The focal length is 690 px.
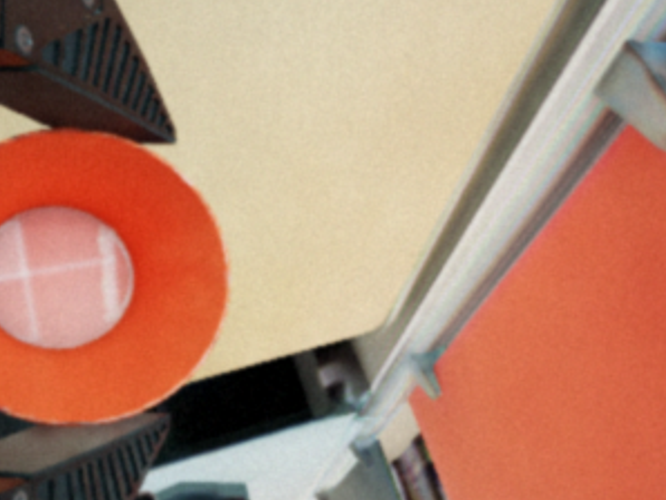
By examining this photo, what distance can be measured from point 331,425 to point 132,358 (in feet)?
3.792

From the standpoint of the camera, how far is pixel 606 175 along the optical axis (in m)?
0.568

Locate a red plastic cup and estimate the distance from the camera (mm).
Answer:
(1,280), 246 mm

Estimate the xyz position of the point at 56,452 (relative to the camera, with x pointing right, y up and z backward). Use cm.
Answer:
(-6.0, -4.5, -15.2)

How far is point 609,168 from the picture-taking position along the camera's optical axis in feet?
1.851

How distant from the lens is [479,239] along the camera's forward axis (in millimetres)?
726

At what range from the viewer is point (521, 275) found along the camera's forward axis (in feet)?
2.376

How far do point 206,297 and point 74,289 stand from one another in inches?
2.91

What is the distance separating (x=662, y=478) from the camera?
573mm

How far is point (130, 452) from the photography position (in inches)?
6.85

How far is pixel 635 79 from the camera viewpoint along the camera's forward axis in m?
0.493

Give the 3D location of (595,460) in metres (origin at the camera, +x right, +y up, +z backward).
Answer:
(0.266, -0.215, -0.663)

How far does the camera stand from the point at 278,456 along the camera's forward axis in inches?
55.98

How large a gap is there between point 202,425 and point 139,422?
4.361ft

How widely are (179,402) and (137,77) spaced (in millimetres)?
1372
